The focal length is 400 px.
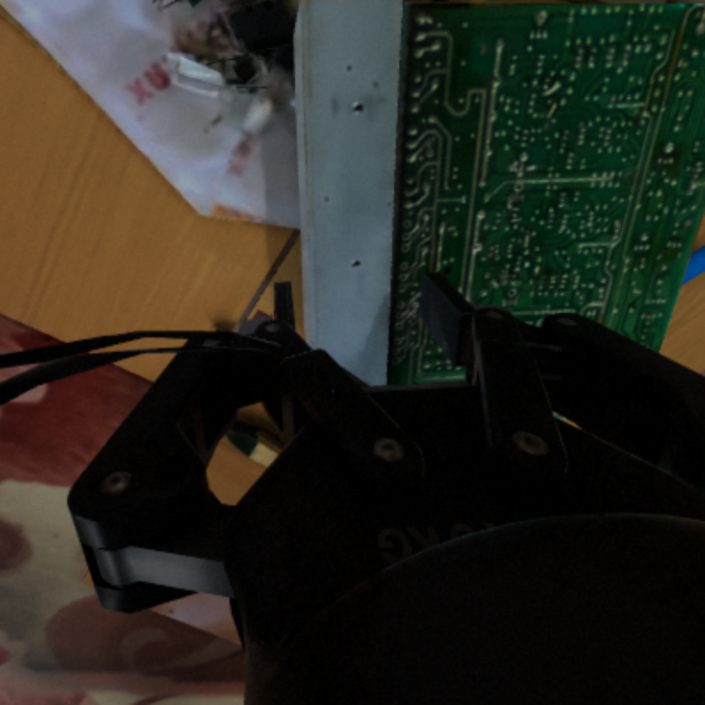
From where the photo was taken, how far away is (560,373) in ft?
0.433

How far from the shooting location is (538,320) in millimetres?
236

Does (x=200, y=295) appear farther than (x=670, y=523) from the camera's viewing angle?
Yes

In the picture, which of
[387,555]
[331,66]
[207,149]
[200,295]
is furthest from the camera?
[200,295]

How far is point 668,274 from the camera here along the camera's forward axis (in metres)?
0.235

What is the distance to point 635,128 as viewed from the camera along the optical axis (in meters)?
0.185

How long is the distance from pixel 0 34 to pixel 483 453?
0.313 meters

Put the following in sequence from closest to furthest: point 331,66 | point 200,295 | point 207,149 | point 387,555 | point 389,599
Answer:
point 389,599 → point 387,555 → point 331,66 → point 207,149 → point 200,295

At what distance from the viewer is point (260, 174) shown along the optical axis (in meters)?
0.226

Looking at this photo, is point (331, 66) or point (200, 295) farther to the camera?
point (200, 295)

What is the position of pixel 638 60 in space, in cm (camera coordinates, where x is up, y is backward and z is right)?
(13.2, -16.7, 12.1)

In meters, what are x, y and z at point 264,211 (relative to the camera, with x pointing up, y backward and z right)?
(0.100, -0.240, -0.062)

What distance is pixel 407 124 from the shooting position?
0.162 metres

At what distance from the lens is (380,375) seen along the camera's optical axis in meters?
0.229

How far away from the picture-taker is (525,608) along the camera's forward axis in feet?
0.136

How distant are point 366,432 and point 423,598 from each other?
0.127 feet

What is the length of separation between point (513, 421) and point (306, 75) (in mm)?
143

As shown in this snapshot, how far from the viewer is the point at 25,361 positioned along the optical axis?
6.7cm

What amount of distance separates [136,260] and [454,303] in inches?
8.79

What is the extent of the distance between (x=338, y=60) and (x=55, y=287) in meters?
0.254

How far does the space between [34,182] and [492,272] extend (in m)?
0.288

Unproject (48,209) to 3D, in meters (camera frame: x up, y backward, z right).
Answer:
(0.101, -0.221, -0.210)
